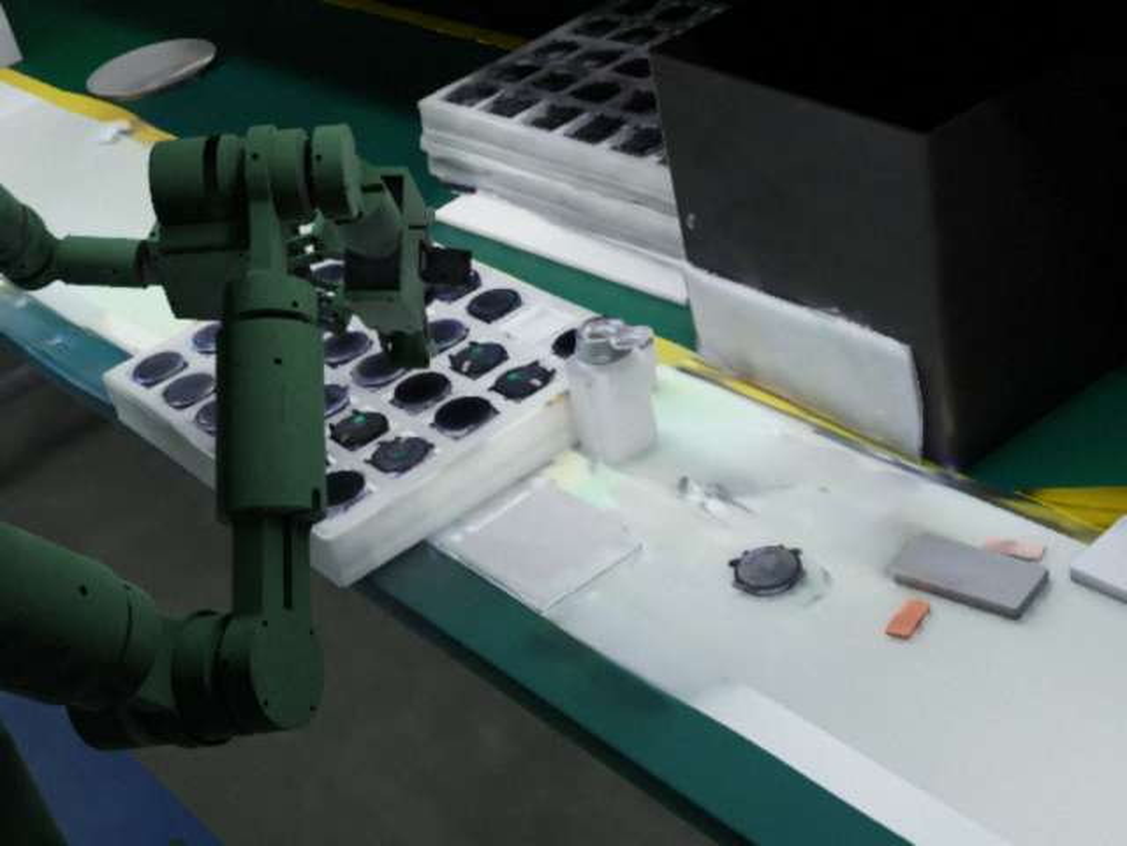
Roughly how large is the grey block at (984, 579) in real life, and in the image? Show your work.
Actual size ≈ 10.2 cm
Edges: (901, 555), (1037, 595)
Apparent size = √((1037 − 901)² + (595 − 555)²) = 142 px
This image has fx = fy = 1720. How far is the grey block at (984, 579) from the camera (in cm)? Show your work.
Depth = focal length × actual size ÷ apparent size = 1720 × 10.2 ÷ 142 = 123.5 cm
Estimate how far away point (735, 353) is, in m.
1.502
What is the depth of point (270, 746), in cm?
236.8
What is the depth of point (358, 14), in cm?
252.1
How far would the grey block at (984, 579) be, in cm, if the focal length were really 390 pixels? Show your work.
Depth = focal length × actual size ÷ apparent size = 390 × 10.2 ÷ 142 = 28.0 cm
